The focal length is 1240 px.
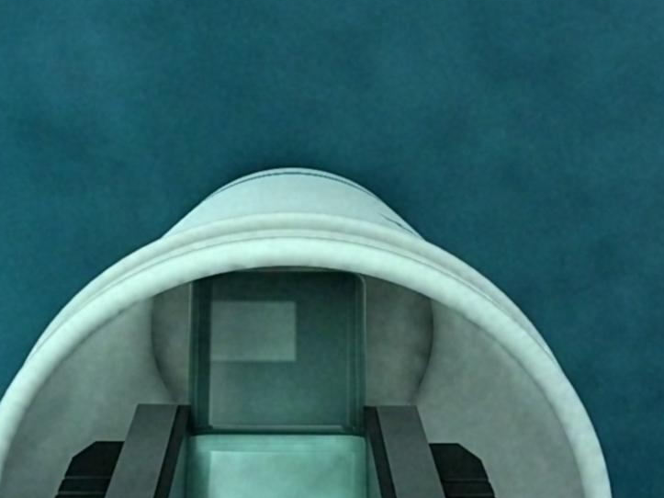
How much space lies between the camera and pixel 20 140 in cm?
23.1

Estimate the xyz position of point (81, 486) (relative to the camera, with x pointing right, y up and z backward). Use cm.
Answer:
(-2.8, -2.7, -13.8)

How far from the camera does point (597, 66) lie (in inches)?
9.10

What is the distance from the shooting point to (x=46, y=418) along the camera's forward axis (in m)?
0.153

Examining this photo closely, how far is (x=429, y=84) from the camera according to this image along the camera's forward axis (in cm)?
23.1

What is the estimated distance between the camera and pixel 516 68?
0.231 m

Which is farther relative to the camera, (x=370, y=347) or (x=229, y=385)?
(x=370, y=347)

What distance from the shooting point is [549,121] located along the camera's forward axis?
9.19 inches

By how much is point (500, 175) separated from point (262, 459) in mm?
105

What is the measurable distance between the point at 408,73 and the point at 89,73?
59 mm

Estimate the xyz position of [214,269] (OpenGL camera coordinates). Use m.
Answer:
(-0.013, -0.002, -0.132)

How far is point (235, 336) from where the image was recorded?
0.502 ft

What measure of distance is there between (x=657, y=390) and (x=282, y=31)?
0.333 ft

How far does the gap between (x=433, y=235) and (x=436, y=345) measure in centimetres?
2.9

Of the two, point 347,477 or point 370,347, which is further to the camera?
point 370,347

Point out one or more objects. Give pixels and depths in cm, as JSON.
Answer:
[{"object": "small translucent box", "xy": [247, 376], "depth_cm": 15.2}]

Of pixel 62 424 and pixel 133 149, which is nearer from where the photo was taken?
pixel 62 424

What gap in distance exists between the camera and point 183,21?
0.227 metres
